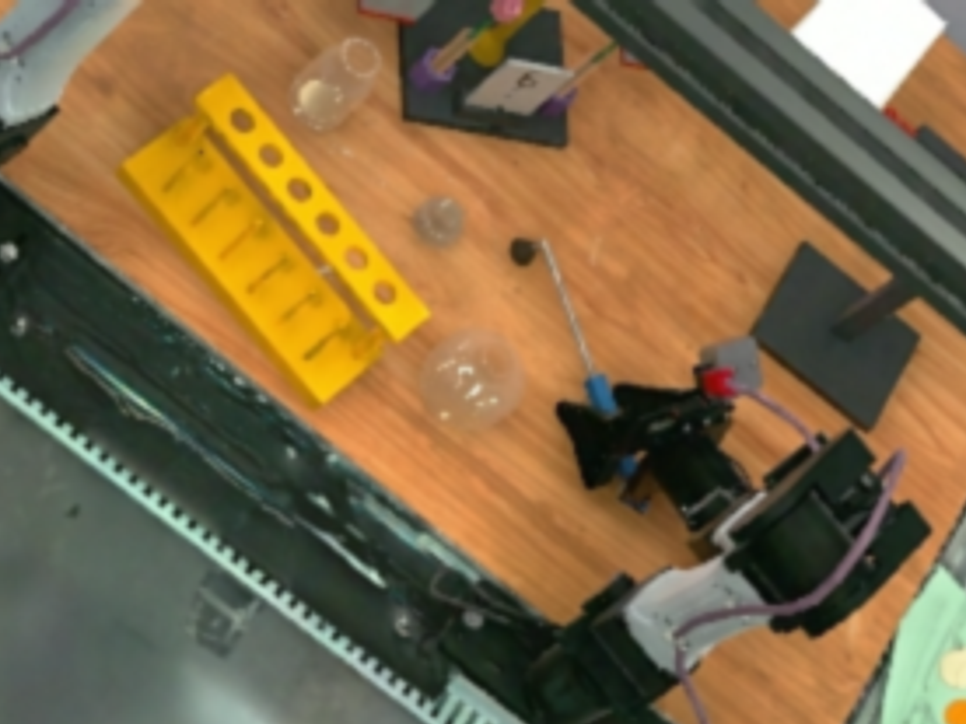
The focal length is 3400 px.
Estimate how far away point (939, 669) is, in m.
2.732
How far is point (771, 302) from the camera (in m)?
2.769
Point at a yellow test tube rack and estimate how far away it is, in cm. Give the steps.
Location: (327, 330)
Edge pixels: (174, 126), (372, 363)
Size in pixels = √((372 - 174)² + (363 - 126)²) = 309 px
Actual size ≈ 22.8 cm
Distance = focal length × actual size / size in pixels = 3400 × 22.8 / 309 = 250.9 cm
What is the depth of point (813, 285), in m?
2.797
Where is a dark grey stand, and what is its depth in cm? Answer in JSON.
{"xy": [803, 330], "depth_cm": 277.6}
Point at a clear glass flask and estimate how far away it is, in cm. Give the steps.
Location: (488, 382)
Edge pixels: (436, 415), (509, 342)
Size in pixels = √((509 - 436)² + (415 - 342)²) = 103 px
Actual size ≈ 7.9 cm
Distance = focal length × actual size / size in pixels = 3400 × 7.9 / 103 = 260.8 cm
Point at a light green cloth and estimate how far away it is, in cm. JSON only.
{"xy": [911, 718], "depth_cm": 270.6}
